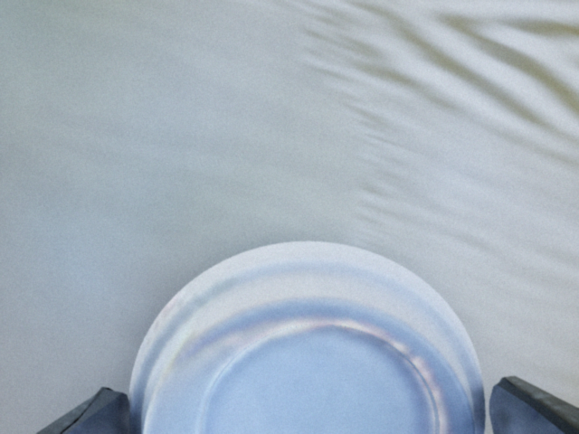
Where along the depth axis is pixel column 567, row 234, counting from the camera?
around 17.7 cm
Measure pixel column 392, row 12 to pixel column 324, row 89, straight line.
around 2.6 cm
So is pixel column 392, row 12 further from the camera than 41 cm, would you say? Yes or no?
no
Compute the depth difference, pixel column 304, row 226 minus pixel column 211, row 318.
around 4.9 cm
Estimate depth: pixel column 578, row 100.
around 16.9 cm
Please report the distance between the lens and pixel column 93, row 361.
around 18.4 cm
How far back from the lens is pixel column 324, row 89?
around 16.8 cm
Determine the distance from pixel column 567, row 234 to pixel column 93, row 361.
around 13.9 cm
